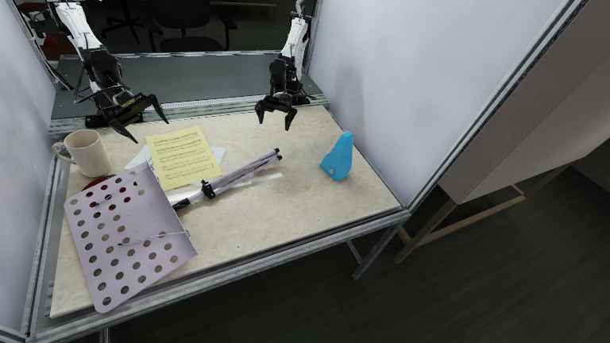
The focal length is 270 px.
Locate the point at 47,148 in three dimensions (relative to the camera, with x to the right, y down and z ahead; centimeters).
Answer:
(-94.0, -8.3, 97.6)

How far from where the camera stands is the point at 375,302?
5.076 ft

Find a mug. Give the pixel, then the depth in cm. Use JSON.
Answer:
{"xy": [90, 148], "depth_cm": 83.5}

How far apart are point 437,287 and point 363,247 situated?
504 millimetres

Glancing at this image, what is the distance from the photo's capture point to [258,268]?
2.690 feet

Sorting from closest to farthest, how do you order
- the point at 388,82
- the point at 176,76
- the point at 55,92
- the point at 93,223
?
the point at 93,223
the point at 388,82
the point at 55,92
the point at 176,76

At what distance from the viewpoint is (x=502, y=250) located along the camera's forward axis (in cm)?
196.5

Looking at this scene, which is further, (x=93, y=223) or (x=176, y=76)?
(x=176, y=76)

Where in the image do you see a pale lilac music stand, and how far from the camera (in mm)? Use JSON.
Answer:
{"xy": [146, 225], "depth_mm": 785}

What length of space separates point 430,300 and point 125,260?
5.321 feet

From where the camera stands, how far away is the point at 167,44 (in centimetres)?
217.7

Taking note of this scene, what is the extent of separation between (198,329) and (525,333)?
6.068ft

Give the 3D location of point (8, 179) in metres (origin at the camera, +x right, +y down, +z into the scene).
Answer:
(-0.805, 0.023, 0.726)

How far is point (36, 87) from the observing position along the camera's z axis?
39.43 inches

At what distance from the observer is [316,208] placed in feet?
3.24

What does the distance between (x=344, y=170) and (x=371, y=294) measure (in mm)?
911

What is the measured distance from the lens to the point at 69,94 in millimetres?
1171

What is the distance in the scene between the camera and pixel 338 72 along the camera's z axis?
4.496 ft

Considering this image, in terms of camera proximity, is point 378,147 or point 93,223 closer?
point 93,223
